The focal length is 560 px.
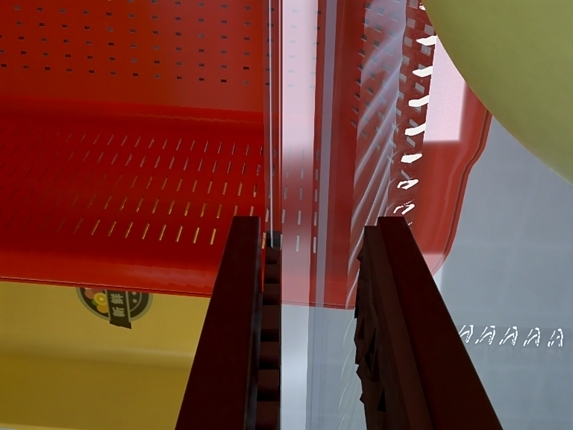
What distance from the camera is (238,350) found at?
0.188ft

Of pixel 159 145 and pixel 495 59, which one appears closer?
pixel 495 59

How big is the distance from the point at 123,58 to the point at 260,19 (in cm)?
7.6

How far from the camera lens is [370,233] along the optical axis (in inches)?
3.05

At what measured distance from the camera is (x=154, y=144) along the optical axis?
0.298 meters

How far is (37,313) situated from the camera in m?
0.379

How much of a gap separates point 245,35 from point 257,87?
0.027 metres

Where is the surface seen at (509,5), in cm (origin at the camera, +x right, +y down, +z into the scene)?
(2.3, -2.2, 5.8)

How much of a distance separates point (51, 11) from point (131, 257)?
0.482 feet

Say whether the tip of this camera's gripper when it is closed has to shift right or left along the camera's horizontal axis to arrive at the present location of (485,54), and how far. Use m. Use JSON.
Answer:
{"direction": "right", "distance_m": 0.018}

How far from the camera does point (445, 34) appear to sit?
70mm

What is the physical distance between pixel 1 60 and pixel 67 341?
19.1cm

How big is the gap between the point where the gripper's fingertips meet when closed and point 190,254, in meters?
0.155

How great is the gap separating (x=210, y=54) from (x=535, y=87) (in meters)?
0.253

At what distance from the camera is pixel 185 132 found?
0.309m

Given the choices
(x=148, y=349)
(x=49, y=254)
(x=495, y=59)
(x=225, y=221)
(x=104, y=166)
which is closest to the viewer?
(x=495, y=59)

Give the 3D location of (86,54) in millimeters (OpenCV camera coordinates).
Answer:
(-106, -85, 298)

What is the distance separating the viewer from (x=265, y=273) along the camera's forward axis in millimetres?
70

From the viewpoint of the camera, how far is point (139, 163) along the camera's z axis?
0.283 metres

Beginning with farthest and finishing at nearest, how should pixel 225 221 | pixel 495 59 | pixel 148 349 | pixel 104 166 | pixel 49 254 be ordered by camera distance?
pixel 148 349
pixel 104 166
pixel 225 221
pixel 49 254
pixel 495 59

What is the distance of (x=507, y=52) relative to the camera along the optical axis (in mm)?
61

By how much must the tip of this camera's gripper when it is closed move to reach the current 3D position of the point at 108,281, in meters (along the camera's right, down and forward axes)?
(-0.078, 0.017, 0.146)

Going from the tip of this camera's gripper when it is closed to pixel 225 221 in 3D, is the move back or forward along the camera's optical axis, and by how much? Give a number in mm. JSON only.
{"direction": "forward", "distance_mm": 166}

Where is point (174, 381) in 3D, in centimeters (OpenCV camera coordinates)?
(-7.5, 11.0, 37.4)

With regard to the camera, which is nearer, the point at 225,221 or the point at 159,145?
the point at 225,221

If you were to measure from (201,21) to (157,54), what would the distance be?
2.9cm

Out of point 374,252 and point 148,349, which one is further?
point 148,349
